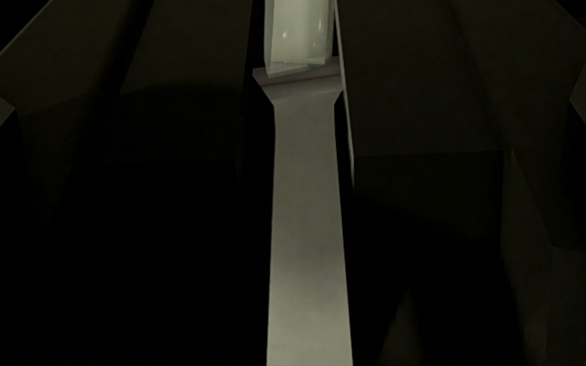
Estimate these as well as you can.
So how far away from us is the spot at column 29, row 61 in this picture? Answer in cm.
6.8 cm
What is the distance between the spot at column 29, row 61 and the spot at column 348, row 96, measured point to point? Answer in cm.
2.0 cm
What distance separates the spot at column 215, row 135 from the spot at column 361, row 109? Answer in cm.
0.8 cm
